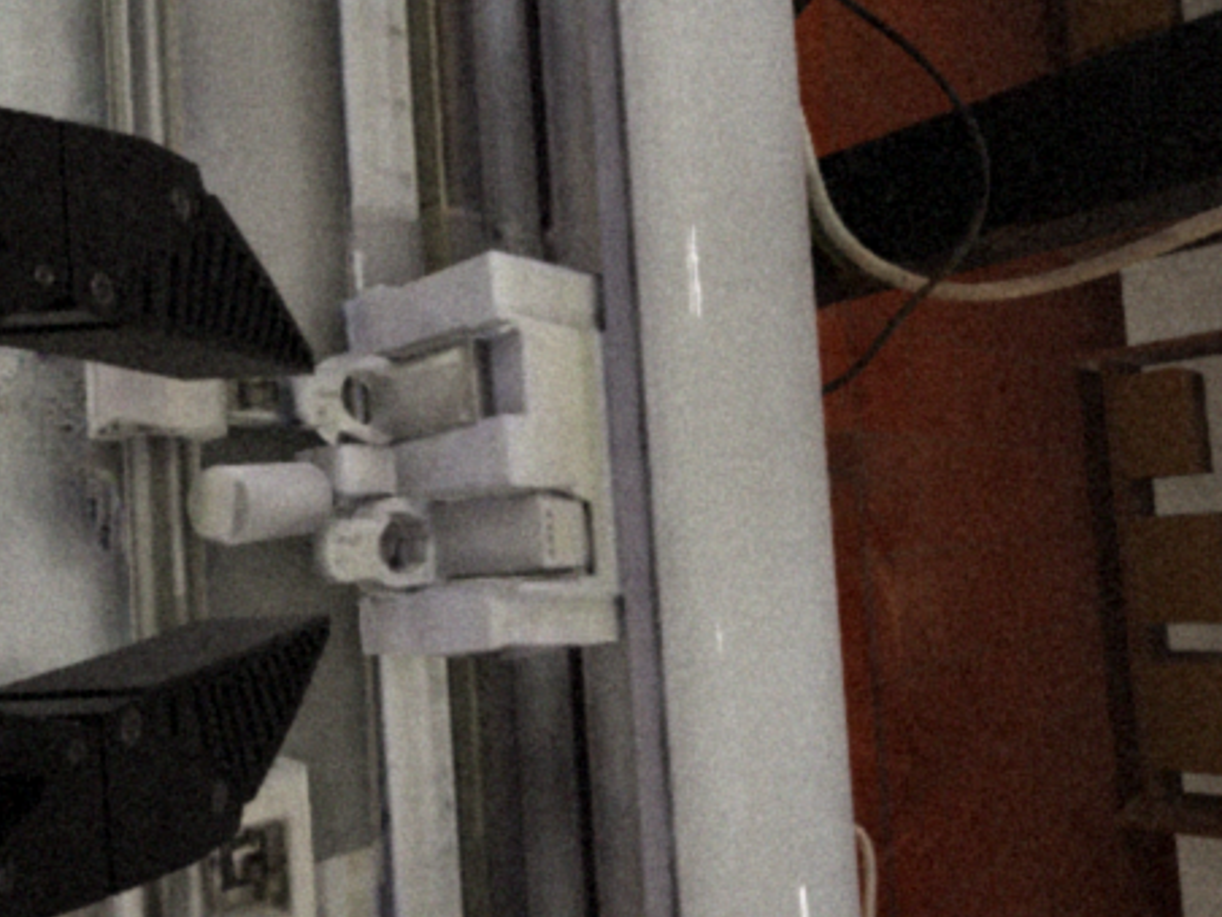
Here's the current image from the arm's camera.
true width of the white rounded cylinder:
0.7 inches
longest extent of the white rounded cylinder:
1.3 inches
